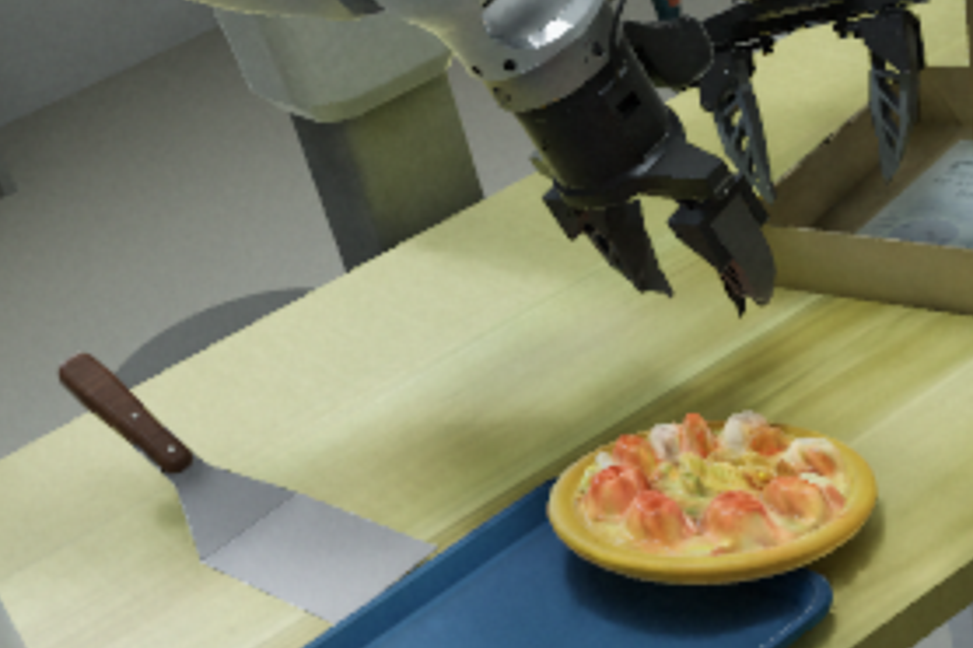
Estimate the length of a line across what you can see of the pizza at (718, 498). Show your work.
Physical size ≈ 16.9 cm
Edge pixels: (549, 508), (878, 489)
Apparent size = √((878 − 549)² + (508 − 489)²) = 330 px
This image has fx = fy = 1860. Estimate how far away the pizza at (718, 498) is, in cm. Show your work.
Distance = focal length × physical size / apparent size = 1860 × 16.9 / 330 = 95.3 cm
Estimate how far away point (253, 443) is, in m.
1.197
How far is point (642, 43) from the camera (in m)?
0.952
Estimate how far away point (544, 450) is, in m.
1.099
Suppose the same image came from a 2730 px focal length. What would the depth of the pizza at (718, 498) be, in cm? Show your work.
Distance = focal length × physical size / apparent size = 2730 × 16.9 / 330 = 139.8 cm
